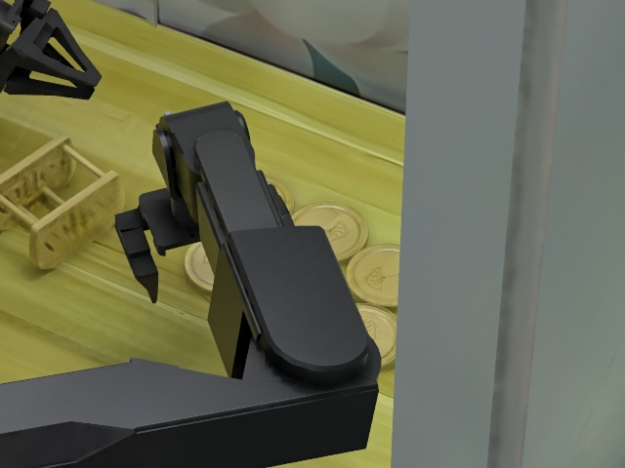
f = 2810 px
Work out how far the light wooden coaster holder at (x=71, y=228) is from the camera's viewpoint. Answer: Around 2.60m.
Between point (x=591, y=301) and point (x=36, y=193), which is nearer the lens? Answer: Should be point (x=591, y=301).
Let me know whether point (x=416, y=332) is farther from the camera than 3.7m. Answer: no
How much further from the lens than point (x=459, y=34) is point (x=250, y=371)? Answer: Roughly 0.44m.
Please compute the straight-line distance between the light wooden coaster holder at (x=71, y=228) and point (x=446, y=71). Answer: That's roughly 1.01m.
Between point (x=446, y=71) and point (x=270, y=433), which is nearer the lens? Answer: Point (x=446, y=71), I think.
